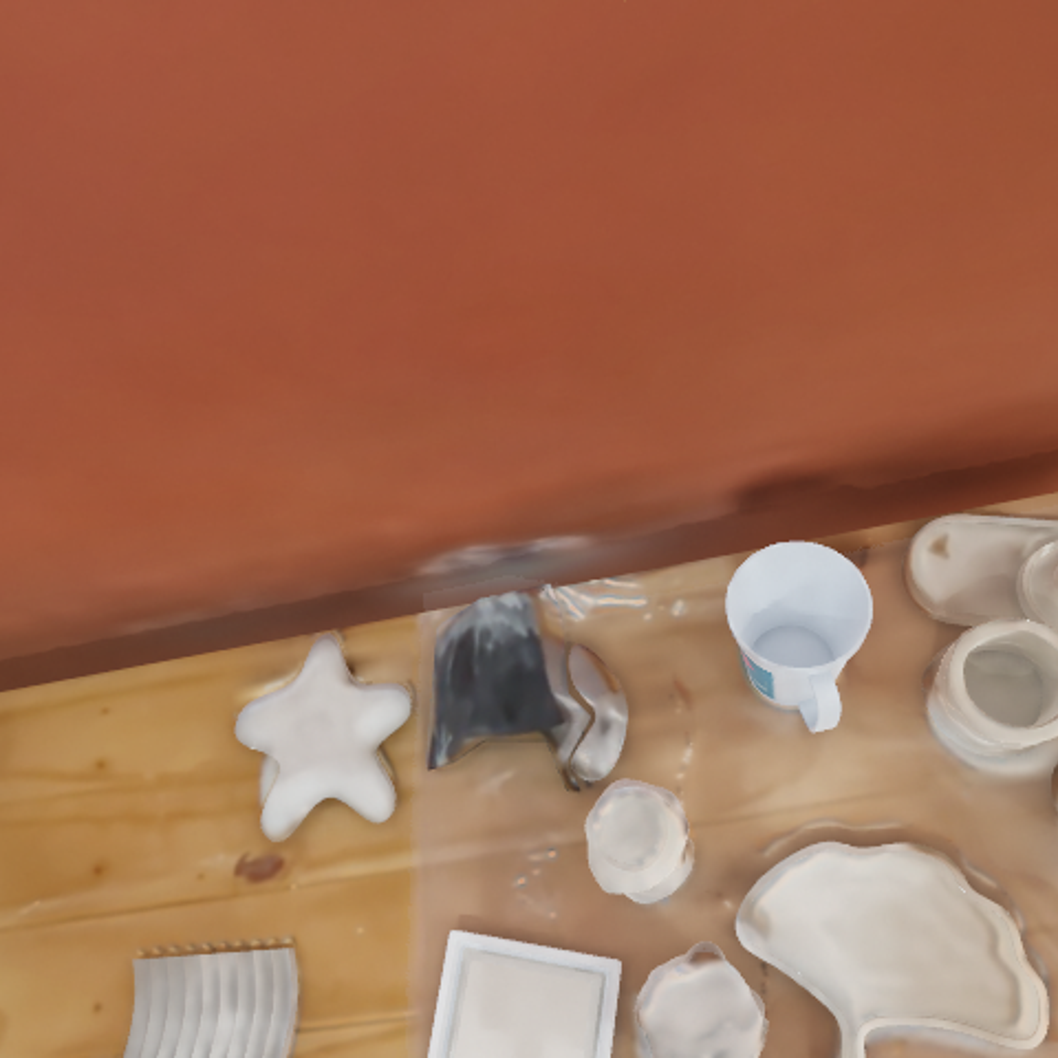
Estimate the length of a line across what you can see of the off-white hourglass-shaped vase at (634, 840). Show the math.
Actual span ≈ 5.7 cm
Opposite edges: (588, 846), (687, 835)
Span in pixels = sqrt((687 - 588)^2 + (846 - 835)^2) = 100 px
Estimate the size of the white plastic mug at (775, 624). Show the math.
Actual span ≈ 8.2 cm
Opposite edges: (725, 607), (856, 651)
Span in pixels = sqrt((856 - 725)^2 + (651 - 607)^2) = 138 px
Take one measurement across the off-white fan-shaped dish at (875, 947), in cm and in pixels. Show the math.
Actual span ≈ 15.3 cm
Opposite edges: (756, 954), (1020, 940)
Span in pixels = sqrt((1020 - 756)^2 + (954 - 940)^2) = 264 px
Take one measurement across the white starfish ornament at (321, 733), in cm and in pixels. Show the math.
Actual span ≈ 11.9 cm
Opposite edges: (251, 747), (407, 717)
Span in pixels = sqrt((407 - 251)^2 + (747 - 717)^2) = 159 px
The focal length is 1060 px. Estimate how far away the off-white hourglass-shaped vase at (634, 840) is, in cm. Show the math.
Depth = focal length * actual span / span in pixels = 1060 * 5.7 / 100 = 60.4 cm
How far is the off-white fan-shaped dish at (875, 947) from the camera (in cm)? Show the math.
Depth = focal length * actual span / span in pixels = 1060 * 15.3 / 264 = 61.4 cm
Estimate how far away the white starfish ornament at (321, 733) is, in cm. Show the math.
Depth = focal length * actual span / span in pixels = 1060 * 11.9 / 159 = 79.3 cm
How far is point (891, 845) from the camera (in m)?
0.657
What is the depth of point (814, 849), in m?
0.665
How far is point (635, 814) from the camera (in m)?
0.612
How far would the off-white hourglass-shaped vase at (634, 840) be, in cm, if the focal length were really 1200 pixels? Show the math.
Depth = focal length * actual span / span in pixels = 1200 * 5.7 / 100 = 68.4 cm
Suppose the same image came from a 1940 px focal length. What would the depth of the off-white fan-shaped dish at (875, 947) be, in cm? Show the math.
Depth = focal length * actual span / span in pixels = 1940 * 15.3 / 264 = 112.4 cm
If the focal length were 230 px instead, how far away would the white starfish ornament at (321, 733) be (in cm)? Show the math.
Depth = focal length * actual span / span in pixels = 230 * 11.9 / 159 = 17.2 cm
